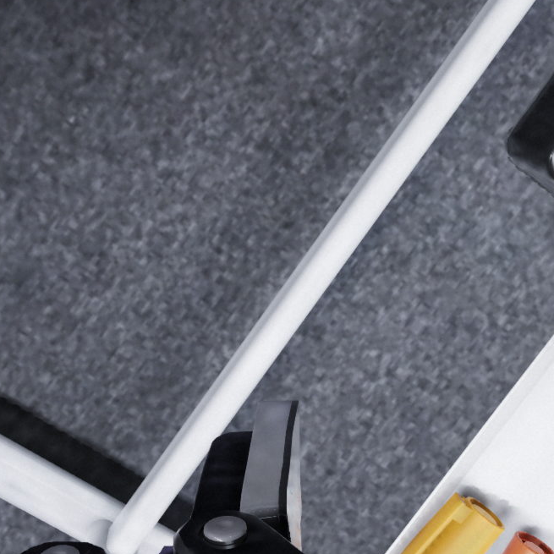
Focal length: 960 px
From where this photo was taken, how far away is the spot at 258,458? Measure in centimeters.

13.4 cm.

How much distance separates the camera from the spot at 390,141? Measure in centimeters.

92.9 cm.

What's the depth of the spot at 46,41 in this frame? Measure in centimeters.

101.0 cm.

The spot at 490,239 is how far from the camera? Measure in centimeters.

110.3 cm.

